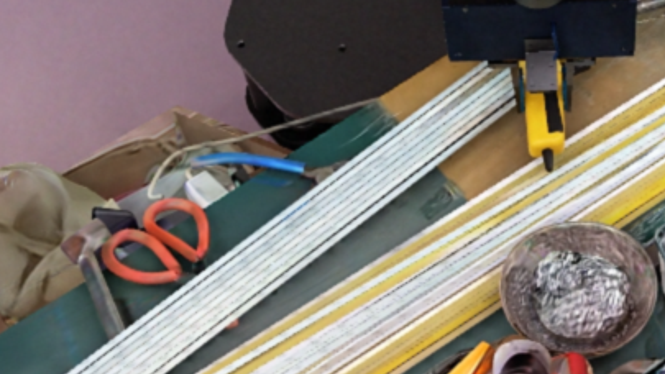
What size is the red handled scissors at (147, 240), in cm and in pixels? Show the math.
Physical size ≈ 9.3 cm
Edge pixels: (108, 239), (209, 243)
Size in the image = √((209 - 108)² + (243 - 239)²) = 101 px
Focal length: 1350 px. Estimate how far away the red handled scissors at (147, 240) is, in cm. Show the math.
Distance = focal length × physical size / size in the image = 1350 × 9.3 / 101 = 124.3 cm
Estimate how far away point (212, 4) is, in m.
2.405
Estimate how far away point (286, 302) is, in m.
1.183
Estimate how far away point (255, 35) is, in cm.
183.7
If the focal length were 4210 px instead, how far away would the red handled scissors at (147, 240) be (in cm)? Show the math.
Distance = focal length × physical size / size in the image = 4210 × 9.3 / 101 = 387.7 cm
